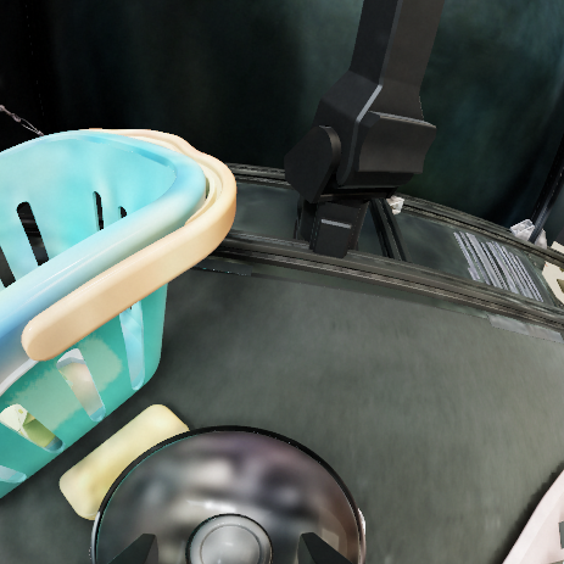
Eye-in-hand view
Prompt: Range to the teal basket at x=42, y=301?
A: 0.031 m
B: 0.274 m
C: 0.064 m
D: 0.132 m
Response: C

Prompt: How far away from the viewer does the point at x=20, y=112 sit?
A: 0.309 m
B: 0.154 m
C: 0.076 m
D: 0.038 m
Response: A

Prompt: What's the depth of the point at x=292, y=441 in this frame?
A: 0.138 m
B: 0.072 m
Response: A

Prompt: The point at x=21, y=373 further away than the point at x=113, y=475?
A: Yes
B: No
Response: B

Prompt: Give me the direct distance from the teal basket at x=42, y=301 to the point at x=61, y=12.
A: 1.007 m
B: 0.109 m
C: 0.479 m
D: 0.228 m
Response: C

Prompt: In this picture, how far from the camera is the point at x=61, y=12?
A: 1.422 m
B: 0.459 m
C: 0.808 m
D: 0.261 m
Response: D

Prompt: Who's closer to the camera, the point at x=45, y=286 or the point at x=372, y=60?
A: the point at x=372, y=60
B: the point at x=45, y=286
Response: B

